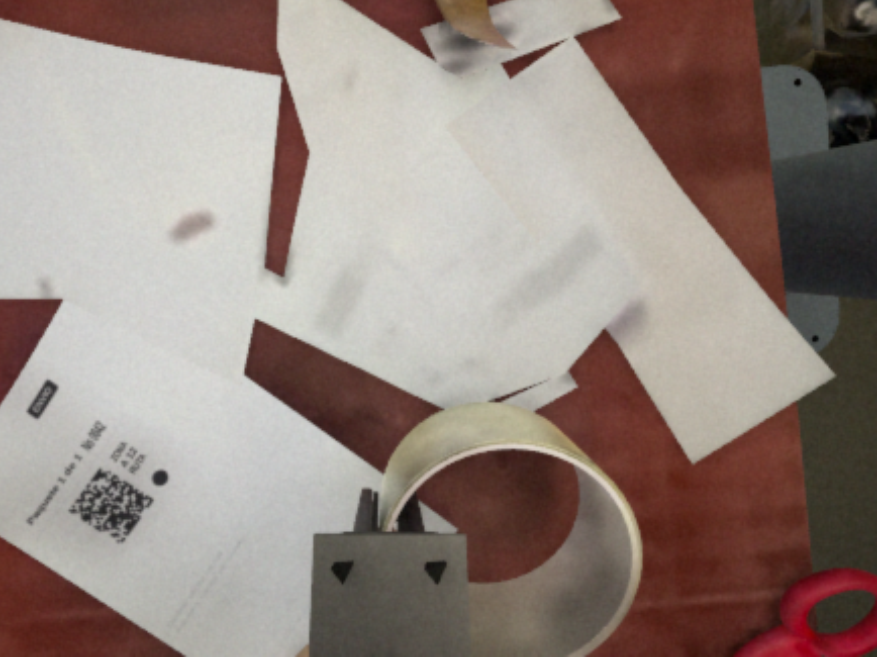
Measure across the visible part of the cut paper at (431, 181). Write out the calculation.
True size ≈ 14.4 cm
Edge pixels: (345, 361), (486, 68)
Size in the image = √((486 − 345)² + (361 − 68)²) = 325 px
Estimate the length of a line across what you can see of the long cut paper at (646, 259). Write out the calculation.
True size ≈ 19.4 cm
Edge pixels: (513, 76), (764, 420)
Size in the image = √((764 − 513)² + (420 − 76)²) = 426 px
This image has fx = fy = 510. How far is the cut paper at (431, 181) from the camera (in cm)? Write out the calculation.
Distance = focal length × true size / size in the image = 510 × 14.4 / 325 = 22.6 cm
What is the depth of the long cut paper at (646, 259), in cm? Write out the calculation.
Distance = focal length × true size / size in the image = 510 × 19.4 / 426 = 23.2 cm
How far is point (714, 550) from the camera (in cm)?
24.4
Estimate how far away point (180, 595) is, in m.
0.245
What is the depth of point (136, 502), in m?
0.241
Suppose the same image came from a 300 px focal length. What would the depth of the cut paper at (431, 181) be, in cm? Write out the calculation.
Distance = focal length × true size / size in the image = 300 × 14.4 / 325 = 13.3 cm
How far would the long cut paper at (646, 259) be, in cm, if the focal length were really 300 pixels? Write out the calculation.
Distance = focal length × true size / size in the image = 300 × 19.4 / 426 = 13.7 cm
